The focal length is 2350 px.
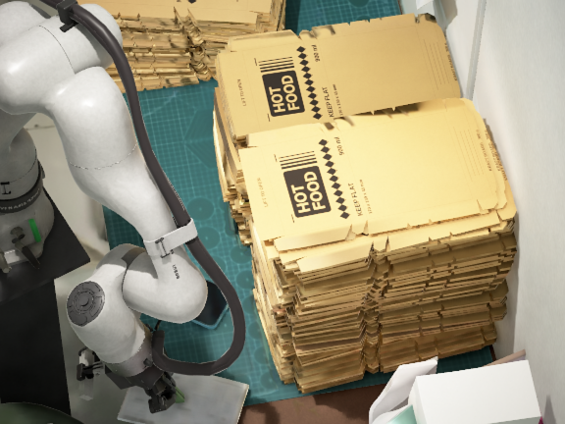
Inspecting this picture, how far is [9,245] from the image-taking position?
158.13 inches

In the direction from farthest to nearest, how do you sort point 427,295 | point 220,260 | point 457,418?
point 220,260
point 427,295
point 457,418

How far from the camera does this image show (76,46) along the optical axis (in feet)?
11.347

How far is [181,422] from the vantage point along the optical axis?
3.854m

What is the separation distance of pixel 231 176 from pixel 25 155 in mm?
344

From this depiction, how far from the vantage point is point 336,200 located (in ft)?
11.926

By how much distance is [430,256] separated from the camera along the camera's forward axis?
12.044 ft

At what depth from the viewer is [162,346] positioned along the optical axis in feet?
12.148

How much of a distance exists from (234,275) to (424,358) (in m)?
0.361

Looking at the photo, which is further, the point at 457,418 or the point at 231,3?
the point at 231,3

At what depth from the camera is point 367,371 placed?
12.881 feet

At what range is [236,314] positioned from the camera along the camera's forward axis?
3.664 meters

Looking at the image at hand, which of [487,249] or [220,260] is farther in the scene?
[220,260]

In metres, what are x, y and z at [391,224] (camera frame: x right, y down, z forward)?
(0.168, 0.019, 3.613)

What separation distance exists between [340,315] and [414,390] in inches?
9.11

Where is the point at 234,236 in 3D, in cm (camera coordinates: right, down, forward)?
(-8.2, 4.2, 406.9)

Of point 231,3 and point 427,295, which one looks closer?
point 427,295

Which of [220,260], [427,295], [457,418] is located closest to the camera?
[457,418]

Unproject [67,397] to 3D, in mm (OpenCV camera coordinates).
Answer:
(-411, 353, 4484)

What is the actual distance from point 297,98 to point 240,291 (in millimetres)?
355

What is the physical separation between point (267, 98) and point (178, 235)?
0.436 meters

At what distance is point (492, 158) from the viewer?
3.687 metres

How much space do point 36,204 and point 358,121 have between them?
24.20 inches
